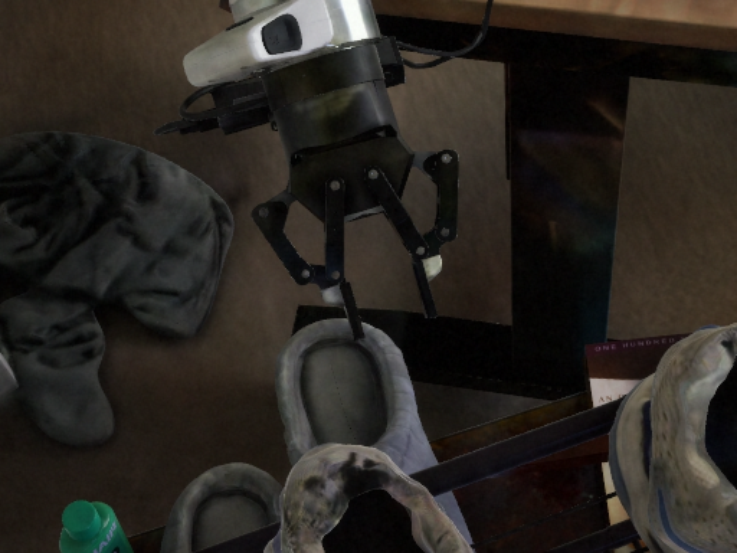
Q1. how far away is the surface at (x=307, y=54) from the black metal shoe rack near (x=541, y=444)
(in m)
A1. About 0.35 m, straight-line.

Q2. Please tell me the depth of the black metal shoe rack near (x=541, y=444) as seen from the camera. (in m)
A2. 0.81 m or so.

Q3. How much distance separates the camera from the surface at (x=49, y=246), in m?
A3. Estimated at 2.15 m.

